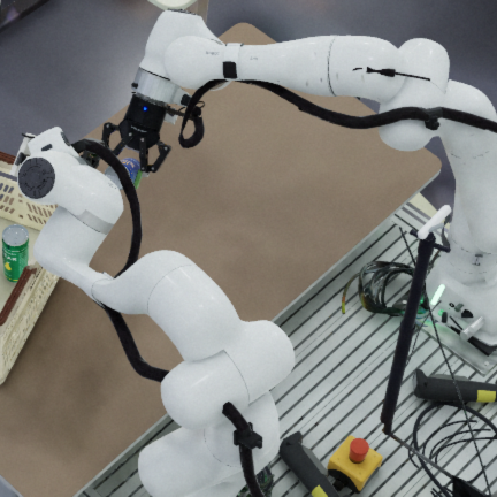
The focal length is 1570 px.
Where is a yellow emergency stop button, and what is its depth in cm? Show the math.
Position in the image: (351, 453)
Endpoints: (334, 452), (369, 481)
Apparent size = √((369 - 334)² + (481 - 452)²) = 45 px
True size ≈ 8.7 cm
Distance = focal length × true size / apparent size = 1570 × 8.7 / 45 = 303.5 cm
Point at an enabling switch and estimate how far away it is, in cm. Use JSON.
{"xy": [486, 391], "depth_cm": 319.5}
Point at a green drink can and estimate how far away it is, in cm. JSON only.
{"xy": [18, 234], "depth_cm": 310.6}
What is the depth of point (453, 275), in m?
3.24
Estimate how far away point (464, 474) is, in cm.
311.6
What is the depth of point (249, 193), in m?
3.36
